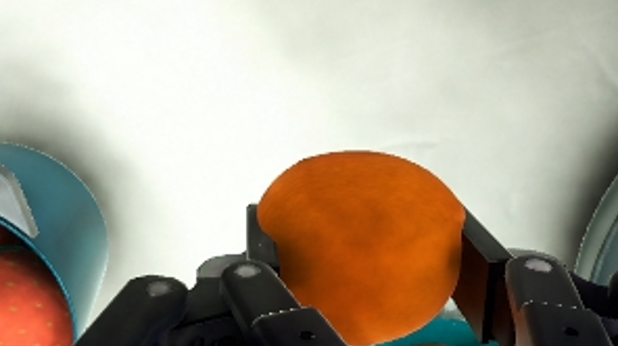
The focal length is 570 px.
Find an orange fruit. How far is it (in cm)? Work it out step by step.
Pixel: (364, 213)
Endpoints: (292, 164), (440, 312)
Size in pixels = √((440 − 292)² + (312 − 164)²) = 209 px
True size ≈ 5.2 cm
Depth = focal length × true size ÷ size in pixels = 570 × 5.2 ÷ 209 = 14.2 cm
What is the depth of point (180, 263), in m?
0.306
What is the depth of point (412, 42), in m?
0.274
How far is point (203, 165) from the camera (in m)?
0.292
